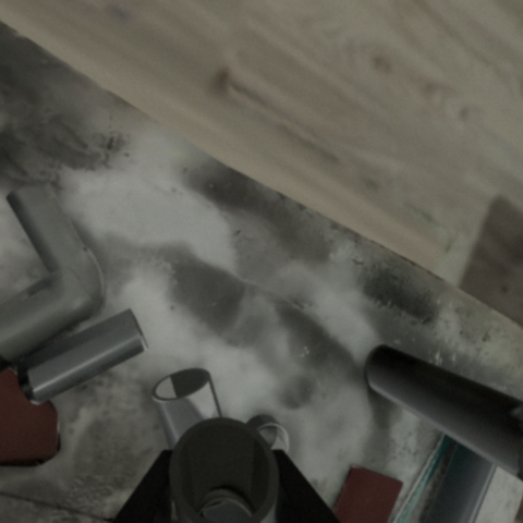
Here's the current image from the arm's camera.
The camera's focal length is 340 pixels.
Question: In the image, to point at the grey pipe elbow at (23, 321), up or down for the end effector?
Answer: up

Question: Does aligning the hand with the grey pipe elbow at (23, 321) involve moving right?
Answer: nope

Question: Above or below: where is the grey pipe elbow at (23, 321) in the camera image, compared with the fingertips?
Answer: above

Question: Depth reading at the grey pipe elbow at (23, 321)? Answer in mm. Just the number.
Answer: 152

